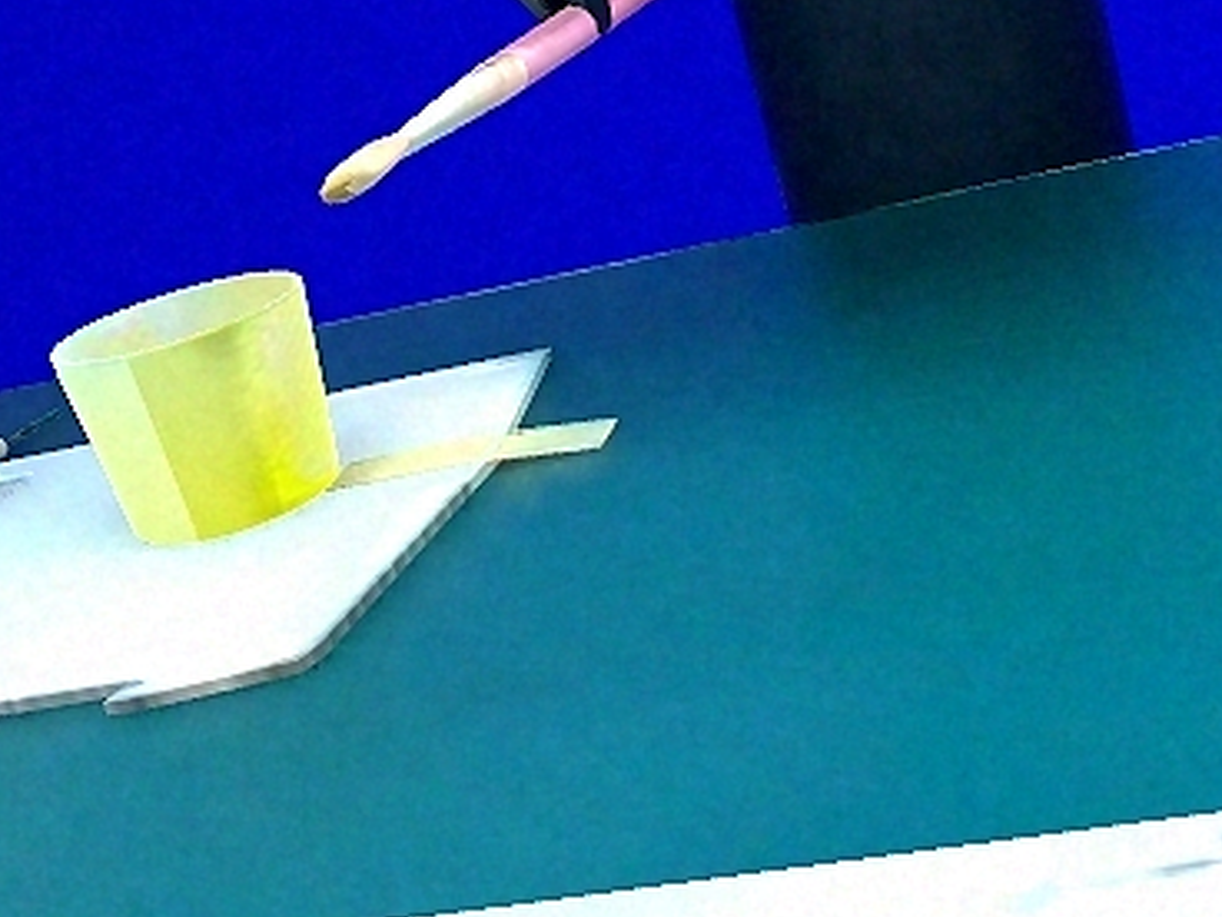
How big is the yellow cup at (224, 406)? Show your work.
Physical size ≈ 5.6 cm
Edge pixels: (93, 450), (322, 374)
Size in the image = sqrt((322 - 93)^2 + (450 - 374)^2) = 241 px
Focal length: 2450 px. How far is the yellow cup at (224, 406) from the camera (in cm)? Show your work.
Distance = focal length * physical size / size in the image = 2450 * 5.6 / 241 = 56.9 cm
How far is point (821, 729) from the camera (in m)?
0.39
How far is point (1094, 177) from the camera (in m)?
0.69
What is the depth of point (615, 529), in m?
0.51
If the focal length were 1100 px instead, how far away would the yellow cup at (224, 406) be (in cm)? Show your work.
Distance = focal length * physical size / size in the image = 1100 * 5.6 / 241 = 25.6 cm
